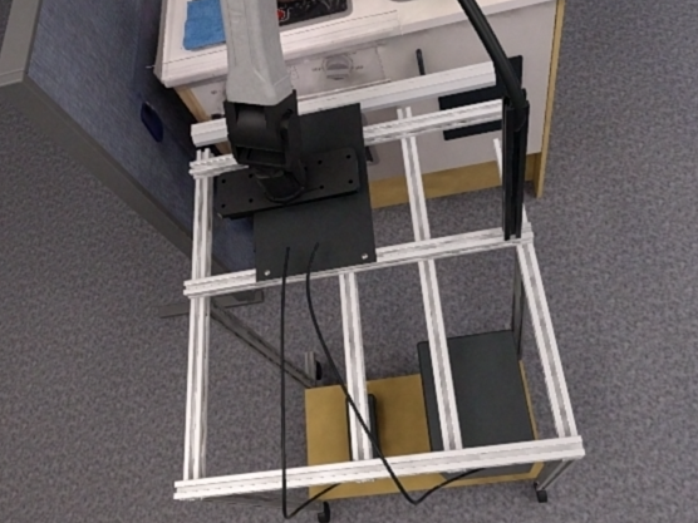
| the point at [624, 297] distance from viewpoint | 1.31 m |
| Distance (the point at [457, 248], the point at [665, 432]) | 0.75 m |
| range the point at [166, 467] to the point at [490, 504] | 0.73 m |
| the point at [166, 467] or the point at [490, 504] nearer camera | the point at [490, 504] |
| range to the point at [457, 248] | 0.74 m |
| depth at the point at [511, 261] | 1.40 m |
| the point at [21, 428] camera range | 1.52 m |
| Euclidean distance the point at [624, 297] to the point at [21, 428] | 1.47 m |
